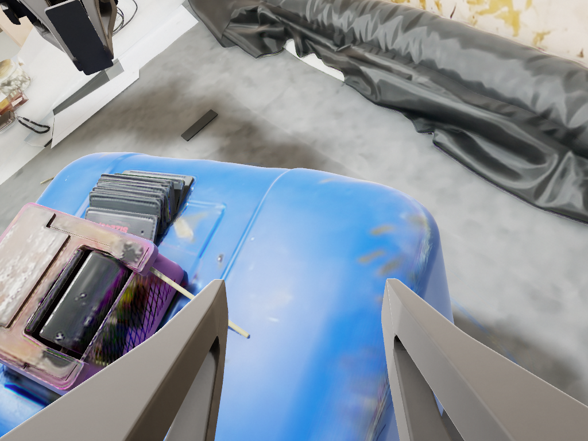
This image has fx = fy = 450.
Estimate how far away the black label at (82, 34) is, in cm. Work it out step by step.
Physical span: about 2.4 cm
Endpoints: (65, 44), (94, 28)
Span in the image = sqrt((94 - 65)^2 + (44 - 28)^2) = 33 px
Depth = focal length * physical span / span in the image = 450 * 2.4 / 33 = 32.7 cm
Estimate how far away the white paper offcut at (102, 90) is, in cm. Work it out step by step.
Physical span: about 22.1 cm
Endpoints: (53, 131), (138, 62)
Span in the image = sqrt((138 - 53)^2 + (131 - 62)^2) = 109 px
Depth = focal length * physical span / span in the image = 450 * 22.1 / 109 = 91.2 cm
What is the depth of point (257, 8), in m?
0.797
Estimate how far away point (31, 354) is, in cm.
21.4
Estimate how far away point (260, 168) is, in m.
0.309
